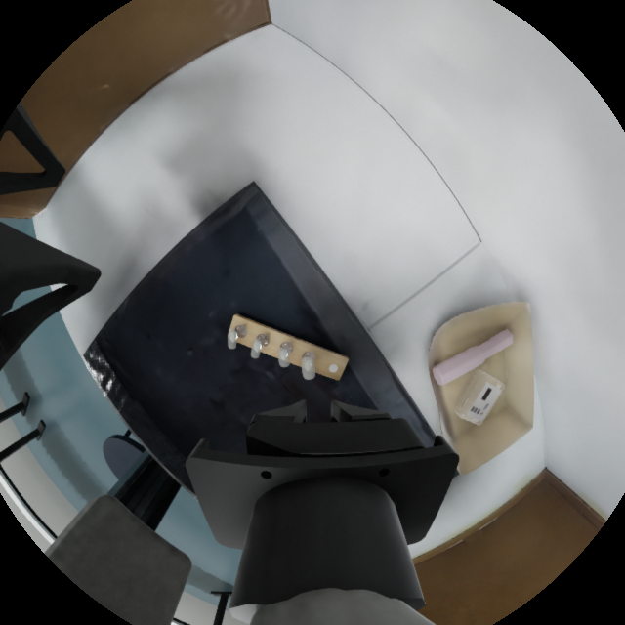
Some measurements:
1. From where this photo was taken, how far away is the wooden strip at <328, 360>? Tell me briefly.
225 millimetres or so.
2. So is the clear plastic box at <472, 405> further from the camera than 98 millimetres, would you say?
Yes.
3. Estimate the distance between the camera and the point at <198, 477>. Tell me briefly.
About 71 millimetres from the camera.
